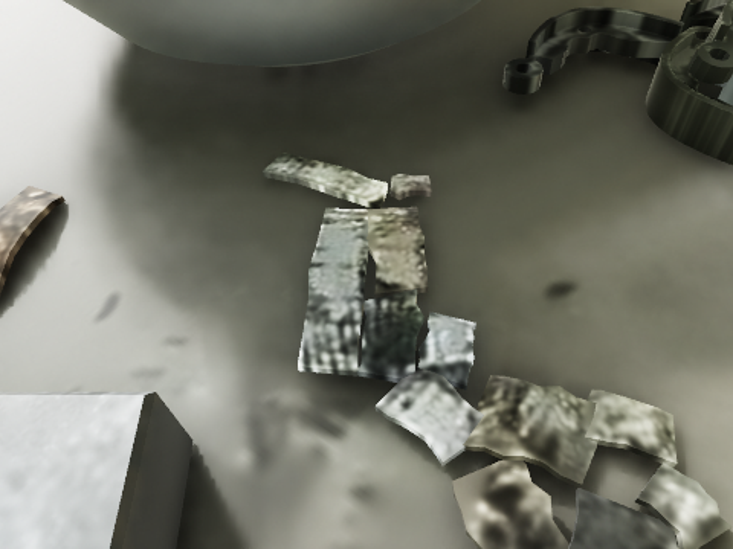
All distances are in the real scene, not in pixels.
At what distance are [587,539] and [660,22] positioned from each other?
0.235 metres

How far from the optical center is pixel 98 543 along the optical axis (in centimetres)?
12.2

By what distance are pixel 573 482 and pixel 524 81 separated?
175 millimetres

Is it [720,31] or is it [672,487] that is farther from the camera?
[720,31]

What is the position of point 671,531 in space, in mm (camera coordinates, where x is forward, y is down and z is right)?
(143, 64, 76)

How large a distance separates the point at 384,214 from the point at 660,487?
0.127m

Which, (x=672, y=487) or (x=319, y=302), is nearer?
(x=672, y=487)

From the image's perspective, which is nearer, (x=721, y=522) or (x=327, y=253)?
(x=721, y=522)

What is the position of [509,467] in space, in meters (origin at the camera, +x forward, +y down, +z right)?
(0.155, 0.053, 0.039)

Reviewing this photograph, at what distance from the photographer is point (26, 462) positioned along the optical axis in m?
0.134

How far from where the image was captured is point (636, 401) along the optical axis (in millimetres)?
163

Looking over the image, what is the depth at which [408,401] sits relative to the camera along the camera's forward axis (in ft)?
0.551

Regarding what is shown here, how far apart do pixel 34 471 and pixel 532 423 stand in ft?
0.416

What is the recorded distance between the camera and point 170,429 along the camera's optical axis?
15.5 centimetres

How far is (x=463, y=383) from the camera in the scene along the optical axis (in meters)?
0.173

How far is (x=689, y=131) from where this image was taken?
0.234m

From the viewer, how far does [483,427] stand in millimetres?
163
